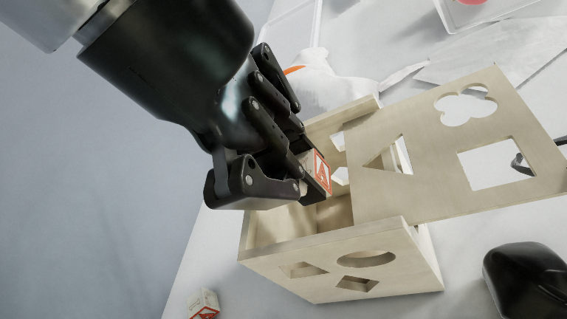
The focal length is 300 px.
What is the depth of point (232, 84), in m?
0.169
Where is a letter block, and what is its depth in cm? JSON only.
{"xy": [201, 303], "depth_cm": 39.3}
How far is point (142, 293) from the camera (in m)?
0.443
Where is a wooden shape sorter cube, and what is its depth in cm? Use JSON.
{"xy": [370, 207], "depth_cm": 22.9}
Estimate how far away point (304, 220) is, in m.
0.368
